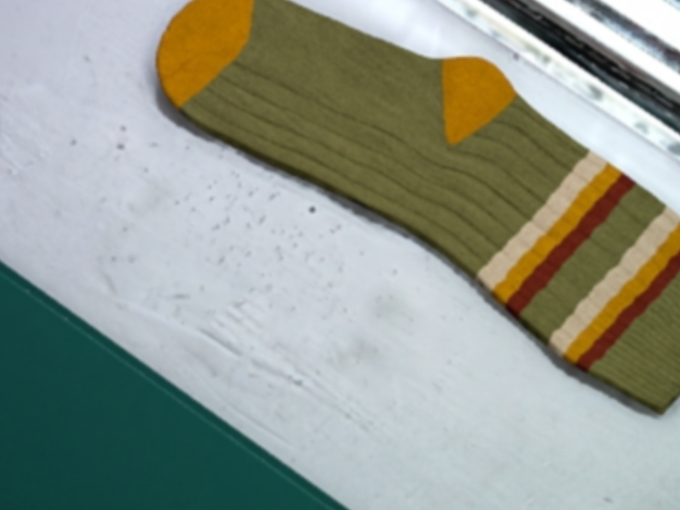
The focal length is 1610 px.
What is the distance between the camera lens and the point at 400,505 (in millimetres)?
787

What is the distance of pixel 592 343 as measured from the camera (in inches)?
31.34

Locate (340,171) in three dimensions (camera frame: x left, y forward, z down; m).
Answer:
(0.000, 0.825, -0.043)

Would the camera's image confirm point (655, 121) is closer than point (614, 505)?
No

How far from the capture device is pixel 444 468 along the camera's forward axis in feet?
2.595

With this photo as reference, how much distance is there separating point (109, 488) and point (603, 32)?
1.348 ft

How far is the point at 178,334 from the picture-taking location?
813 millimetres

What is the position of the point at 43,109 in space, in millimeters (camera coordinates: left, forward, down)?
(157, 847, -77)

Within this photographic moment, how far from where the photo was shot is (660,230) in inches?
31.95

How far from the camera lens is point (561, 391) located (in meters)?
0.800

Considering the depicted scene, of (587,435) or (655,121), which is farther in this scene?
(655,121)

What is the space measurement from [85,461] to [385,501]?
0.829 feet

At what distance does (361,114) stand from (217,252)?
103 millimetres

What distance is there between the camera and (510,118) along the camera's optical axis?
830 millimetres

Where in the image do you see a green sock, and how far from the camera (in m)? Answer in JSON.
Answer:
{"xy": [594, 228], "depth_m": 0.813}

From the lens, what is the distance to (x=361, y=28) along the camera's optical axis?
85.4cm

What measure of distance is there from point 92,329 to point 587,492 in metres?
0.259
